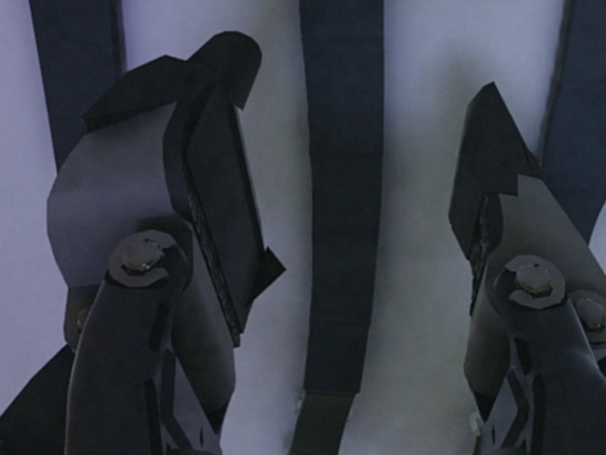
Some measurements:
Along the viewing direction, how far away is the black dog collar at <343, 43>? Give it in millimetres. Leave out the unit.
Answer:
151
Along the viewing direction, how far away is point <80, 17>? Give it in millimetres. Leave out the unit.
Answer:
157
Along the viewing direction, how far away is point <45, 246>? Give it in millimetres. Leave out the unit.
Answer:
216
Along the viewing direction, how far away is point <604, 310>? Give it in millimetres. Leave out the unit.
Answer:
87
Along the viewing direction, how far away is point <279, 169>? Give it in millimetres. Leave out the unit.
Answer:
188
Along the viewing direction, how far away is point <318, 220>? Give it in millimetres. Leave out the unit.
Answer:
191
